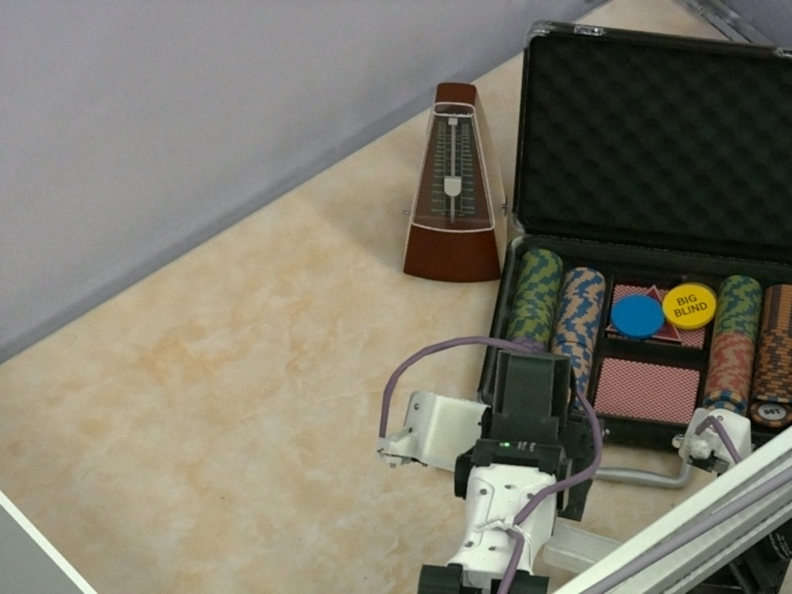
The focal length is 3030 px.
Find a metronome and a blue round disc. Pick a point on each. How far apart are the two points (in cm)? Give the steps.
Metronome: pixel (421, 258), depth ≈ 285.6 cm
Blue round disc: pixel (640, 313), depth ≈ 280.6 cm
Offset across the image ≈ 20.8 cm
Depth offset = 285.6 - 280.6 = 5.0 cm
Straight-line distance = √(offset across the image² + depth offset²) = √(20.8² + 5.0²) = 21.4 cm
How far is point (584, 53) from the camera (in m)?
2.781
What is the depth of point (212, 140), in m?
2.883
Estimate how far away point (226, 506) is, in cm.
271.0
